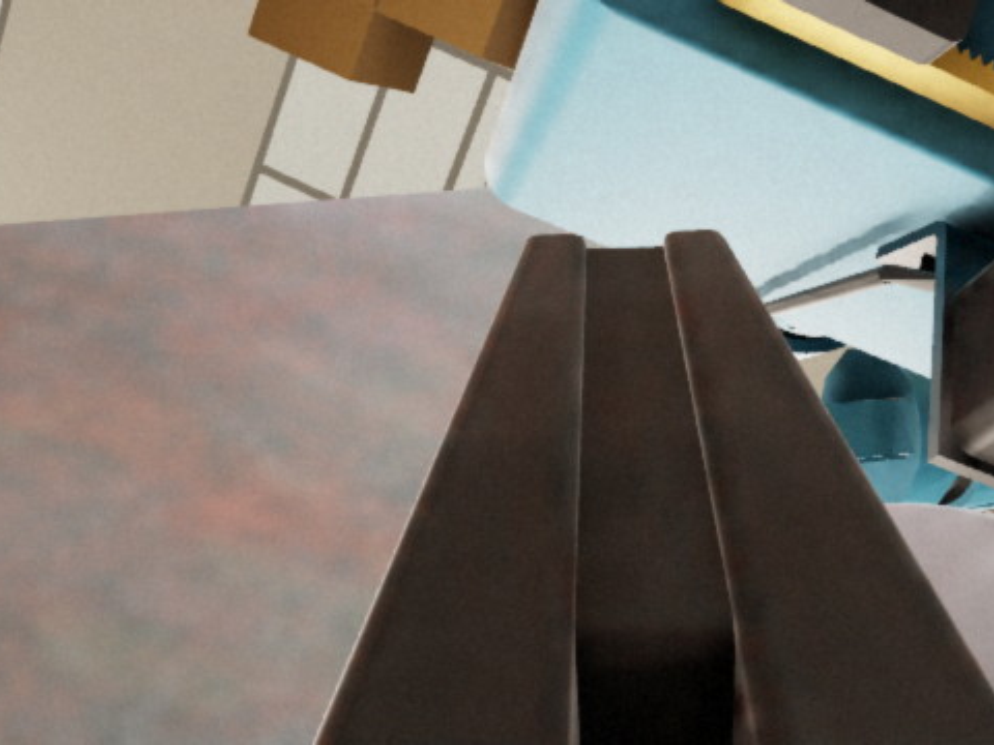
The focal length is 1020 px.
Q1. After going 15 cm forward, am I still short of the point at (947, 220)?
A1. No

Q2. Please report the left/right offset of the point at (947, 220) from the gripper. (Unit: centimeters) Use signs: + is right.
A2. 4.3

